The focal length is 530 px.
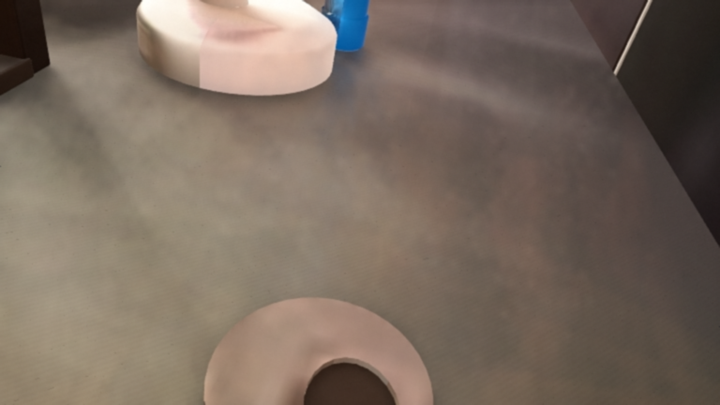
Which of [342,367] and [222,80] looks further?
[222,80]

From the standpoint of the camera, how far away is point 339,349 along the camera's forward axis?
0.464ft

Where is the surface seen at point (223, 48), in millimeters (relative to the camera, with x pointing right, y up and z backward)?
(-63, 72, -246)

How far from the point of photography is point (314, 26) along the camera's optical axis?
278 mm

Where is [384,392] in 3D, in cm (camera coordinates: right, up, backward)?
(0.6, -4.9, -13.6)

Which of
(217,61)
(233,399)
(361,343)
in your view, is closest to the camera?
(233,399)

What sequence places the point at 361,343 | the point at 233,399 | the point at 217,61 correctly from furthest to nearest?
the point at 217,61 > the point at 361,343 > the point at 233,399

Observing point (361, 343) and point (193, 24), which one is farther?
point (193, 24)

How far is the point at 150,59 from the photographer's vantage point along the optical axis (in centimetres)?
26.3

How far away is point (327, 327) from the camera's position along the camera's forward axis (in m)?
0.15

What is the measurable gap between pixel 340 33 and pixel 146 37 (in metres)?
0.12

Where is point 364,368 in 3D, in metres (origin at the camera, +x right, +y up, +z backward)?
(0.001, -0.044, -0.140)

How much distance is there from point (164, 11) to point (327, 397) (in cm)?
20.9

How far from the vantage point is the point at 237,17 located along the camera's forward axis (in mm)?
264

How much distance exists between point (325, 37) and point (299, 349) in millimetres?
188

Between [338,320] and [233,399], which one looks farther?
[338,320]

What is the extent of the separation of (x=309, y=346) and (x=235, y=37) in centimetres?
16.5

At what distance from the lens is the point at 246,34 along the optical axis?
25.2 centimetres

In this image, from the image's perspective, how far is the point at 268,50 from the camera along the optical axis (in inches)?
9.93

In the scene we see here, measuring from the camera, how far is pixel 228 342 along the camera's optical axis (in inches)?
5.38

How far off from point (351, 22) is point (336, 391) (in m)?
0.24

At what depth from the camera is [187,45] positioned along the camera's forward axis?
246 millimetres
